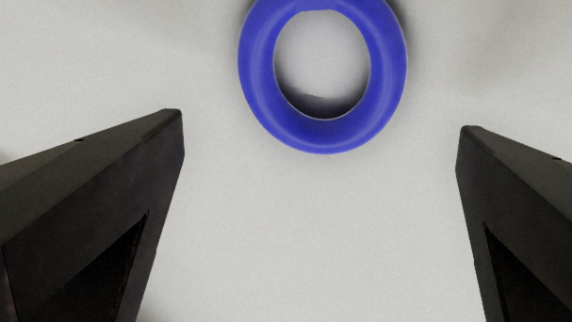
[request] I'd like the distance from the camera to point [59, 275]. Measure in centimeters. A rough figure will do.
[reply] 11cm
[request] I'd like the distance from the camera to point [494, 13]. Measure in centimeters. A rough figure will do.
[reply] 17cm
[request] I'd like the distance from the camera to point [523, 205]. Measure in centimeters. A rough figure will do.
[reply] 13cm
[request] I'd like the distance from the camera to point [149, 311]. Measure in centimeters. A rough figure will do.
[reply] 23cm
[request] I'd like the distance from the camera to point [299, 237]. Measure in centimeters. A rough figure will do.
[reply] 21cm
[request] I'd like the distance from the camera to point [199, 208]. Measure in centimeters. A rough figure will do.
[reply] 21cm
